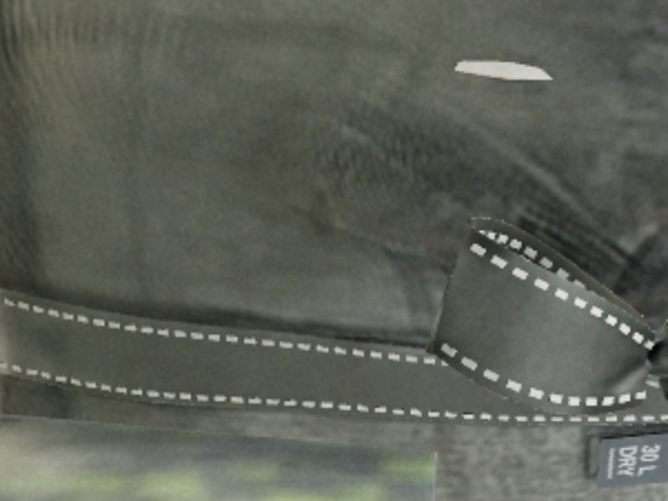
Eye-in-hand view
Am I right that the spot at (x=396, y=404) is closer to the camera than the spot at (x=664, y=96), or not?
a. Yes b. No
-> b. No
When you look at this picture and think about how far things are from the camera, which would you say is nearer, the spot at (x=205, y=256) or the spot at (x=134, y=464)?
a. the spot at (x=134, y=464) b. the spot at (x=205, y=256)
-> a. the spot at (x=134, y=464)
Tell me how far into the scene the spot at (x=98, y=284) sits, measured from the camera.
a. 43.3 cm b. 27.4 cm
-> b. 27.4 cm
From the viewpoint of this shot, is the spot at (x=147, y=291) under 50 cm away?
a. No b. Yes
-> b. Yes
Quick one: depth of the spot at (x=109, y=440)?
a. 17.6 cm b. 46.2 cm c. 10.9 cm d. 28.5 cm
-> a. 17.6 cm
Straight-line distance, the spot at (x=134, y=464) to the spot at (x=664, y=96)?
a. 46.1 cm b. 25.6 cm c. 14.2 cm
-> c. 14.2 cm
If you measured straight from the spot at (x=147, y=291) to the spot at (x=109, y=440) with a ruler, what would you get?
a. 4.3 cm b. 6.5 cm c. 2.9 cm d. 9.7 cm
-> d. 9.7 cm
